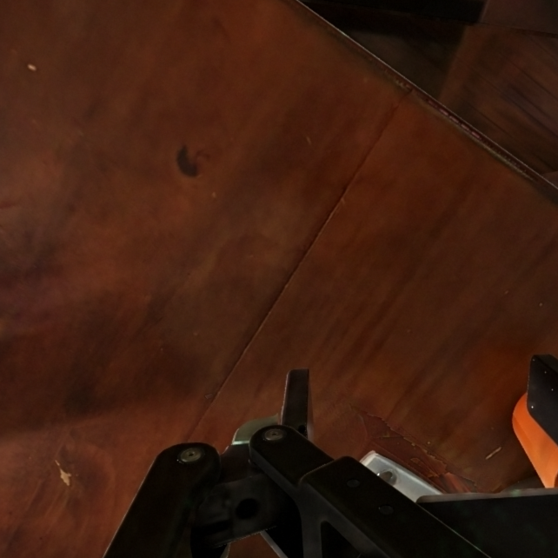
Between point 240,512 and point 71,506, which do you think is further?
point 71,506

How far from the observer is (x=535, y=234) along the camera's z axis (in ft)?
1.060

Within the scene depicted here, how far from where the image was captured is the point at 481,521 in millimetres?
79

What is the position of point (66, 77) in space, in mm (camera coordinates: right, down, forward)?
(-130, -124, 322)

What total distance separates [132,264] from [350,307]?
15.7 cm

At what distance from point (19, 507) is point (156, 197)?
282 mm

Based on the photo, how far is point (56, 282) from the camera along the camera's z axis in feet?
1.169

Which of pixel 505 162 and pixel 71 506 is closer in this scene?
pixel 505 162

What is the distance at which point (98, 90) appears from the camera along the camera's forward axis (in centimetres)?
32.2

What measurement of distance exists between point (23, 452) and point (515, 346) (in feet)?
1.286

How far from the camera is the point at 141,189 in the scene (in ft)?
1.102

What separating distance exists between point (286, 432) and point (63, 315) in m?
0.295

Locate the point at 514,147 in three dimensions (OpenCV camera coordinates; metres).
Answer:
(0.521, -0.289, 1.015)

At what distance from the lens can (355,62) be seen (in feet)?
1.003

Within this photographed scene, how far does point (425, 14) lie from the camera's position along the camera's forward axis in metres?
0.870

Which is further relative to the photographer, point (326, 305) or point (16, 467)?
point (16, 467)

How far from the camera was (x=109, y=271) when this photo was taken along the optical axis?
35.2cm

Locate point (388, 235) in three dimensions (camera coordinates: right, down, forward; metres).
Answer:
(0.078, -0.030, 0.331)

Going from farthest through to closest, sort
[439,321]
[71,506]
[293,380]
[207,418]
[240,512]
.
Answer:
[71,506]
[207,418]
[439,321]
[293,380]
[240,512]

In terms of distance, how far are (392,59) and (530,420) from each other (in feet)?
2.846

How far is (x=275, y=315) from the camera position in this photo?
13.84 inches

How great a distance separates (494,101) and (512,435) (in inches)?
33.59

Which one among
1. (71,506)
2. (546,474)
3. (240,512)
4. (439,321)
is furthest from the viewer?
(71,506)
